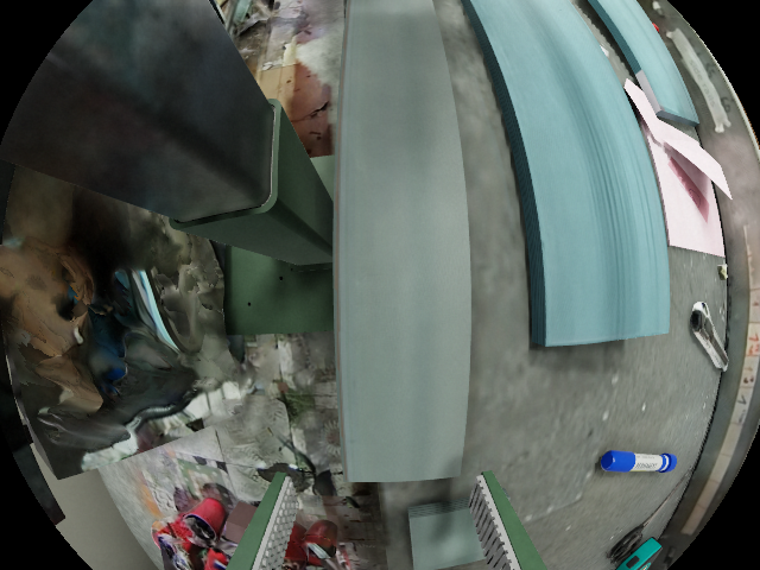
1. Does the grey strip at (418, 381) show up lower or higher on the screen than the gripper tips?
The grey strip at (418, 381) is higher in the photo.
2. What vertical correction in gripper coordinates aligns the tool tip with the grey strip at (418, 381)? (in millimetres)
The up/down move of the end effector in its own frame that lines it up with the grey strip at (418, 381) is 43 millimeters up.
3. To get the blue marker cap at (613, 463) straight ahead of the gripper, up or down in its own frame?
In the tool frame, pointing straight at the blue marker cap at (613, 463) requires the gripper to move down.
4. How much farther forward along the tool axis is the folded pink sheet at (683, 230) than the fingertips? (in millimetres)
The folded pink sheet at (683, 230): 50 millimeters.
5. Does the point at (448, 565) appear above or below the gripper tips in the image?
In the image, the point at (448, 565) is below the gripper tips.
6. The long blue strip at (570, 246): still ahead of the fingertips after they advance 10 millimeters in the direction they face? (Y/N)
Y.
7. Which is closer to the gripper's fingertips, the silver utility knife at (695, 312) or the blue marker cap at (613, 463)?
My pick is the blue marker cap.
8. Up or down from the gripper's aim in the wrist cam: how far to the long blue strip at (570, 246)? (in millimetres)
Shift 109 millimeters up to line up.
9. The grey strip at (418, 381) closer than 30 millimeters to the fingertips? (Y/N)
N.
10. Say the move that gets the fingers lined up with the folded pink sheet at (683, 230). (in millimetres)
Move the gripper 267 millimeters to the right and 134 millimeters up.
